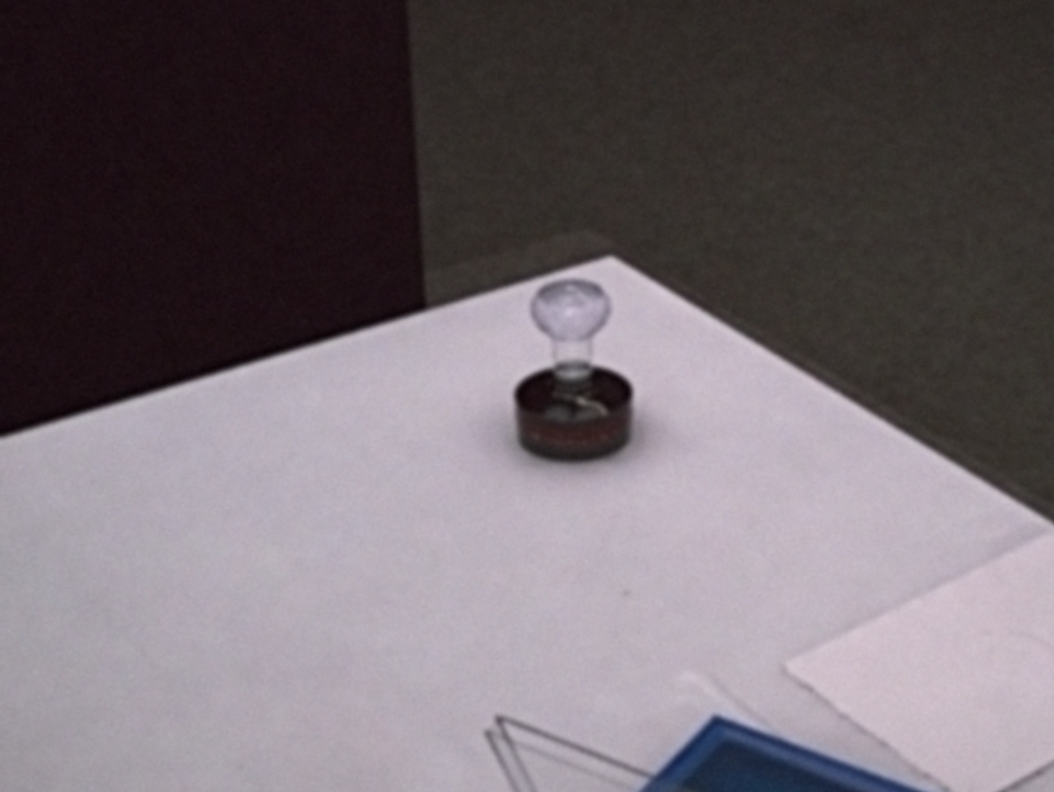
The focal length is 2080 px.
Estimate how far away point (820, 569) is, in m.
0.833
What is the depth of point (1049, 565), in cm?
83.3
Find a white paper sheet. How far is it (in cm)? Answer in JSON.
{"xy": [1025, 703], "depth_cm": 75.2}
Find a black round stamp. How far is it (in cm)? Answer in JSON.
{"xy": [552, 405], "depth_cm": 90.6}
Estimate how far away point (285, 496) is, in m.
0.883
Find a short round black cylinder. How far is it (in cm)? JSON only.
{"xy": [565, 450], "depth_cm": 90.4}
